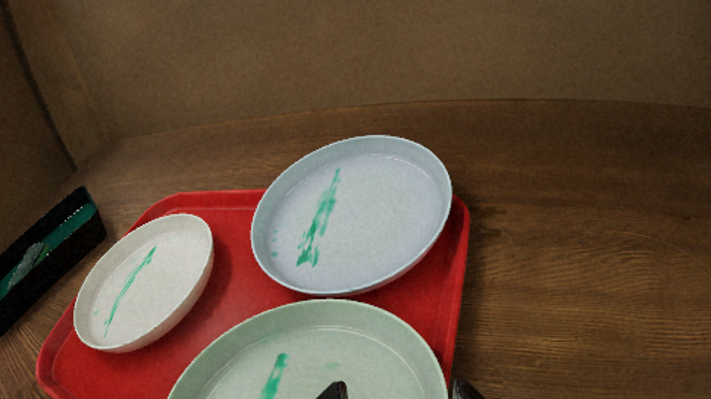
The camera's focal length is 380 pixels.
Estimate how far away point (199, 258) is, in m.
0.35
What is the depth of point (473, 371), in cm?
22.0
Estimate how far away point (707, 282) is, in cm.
21.7
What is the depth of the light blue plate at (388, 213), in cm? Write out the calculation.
Physical size ≈ 18.4 cm
Edge pixels: (252, 249), (450, 183)
Size in the image = √((450 - 252)² + (249 - 183)²) = 209 px
Depth = focal length · physical size / size in the image = 380 · 18.4 / 209 = 33.5 cm
